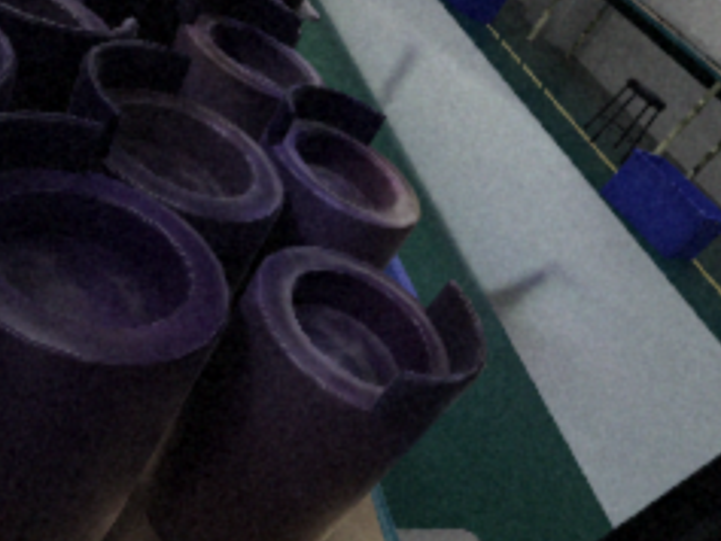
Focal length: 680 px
What's the depth to pixel (117,299)? Answer: 76 millimetres.
Tell me the distance from the viewpoint to pixel (333,463). Answer: 80 millimetres.
What's the distance to pixel (132,199) from the camera position? Answer: 82 millimetres.
How far away from the viewer does pixel (418,317) sit? Answer: 96 millimetres.
What's the camera's distance to pixel (524,420)? Answer: 1678 millimetres.
Along the viewing direction, how far away is pixel (500,354)? Answer: 1868 millimetres.
Estimate the distance from the camera to pixel (135,262). Answer: 84 millimetres.
